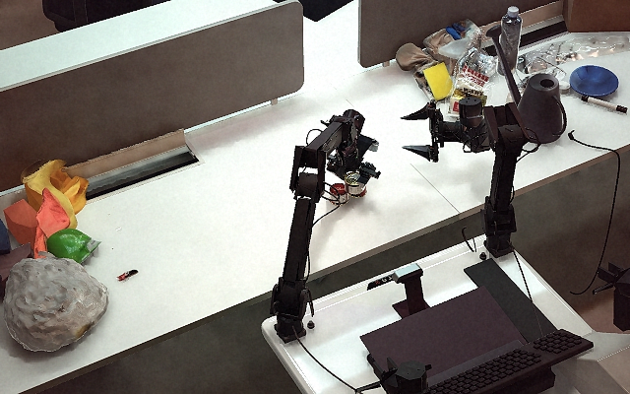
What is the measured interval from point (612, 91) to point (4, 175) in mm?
1805

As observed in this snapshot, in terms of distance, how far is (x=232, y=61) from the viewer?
3330mm

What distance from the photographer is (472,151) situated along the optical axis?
3004 mm

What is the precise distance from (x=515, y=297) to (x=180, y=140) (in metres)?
1.094

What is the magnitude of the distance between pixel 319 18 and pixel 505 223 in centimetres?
122.6

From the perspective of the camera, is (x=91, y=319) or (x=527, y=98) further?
(x=527, y=98)

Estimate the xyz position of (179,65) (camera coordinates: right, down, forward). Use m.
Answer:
(-0.380, -0.369, 3.242)

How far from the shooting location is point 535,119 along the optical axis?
130.21 inches

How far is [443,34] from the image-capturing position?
3.584 metres

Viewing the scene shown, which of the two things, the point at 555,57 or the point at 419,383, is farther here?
the point at 555,57

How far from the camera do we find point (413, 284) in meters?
2.812

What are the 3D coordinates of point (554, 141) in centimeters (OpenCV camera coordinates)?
(69.7, -16.2, 335.6)

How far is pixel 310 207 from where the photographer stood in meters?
2.710

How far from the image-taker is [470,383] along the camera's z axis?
256.7 cm

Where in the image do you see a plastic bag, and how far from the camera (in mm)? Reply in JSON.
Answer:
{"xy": [37, 309], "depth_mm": 2720}

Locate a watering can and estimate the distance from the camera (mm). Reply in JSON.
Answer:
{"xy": [547, 103], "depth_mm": 3280}

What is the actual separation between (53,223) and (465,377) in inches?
45.59

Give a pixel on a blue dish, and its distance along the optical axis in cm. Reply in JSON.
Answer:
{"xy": [583, 76], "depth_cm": 358.8}

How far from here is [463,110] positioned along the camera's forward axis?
9.945 feet

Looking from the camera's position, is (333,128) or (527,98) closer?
(333,128)
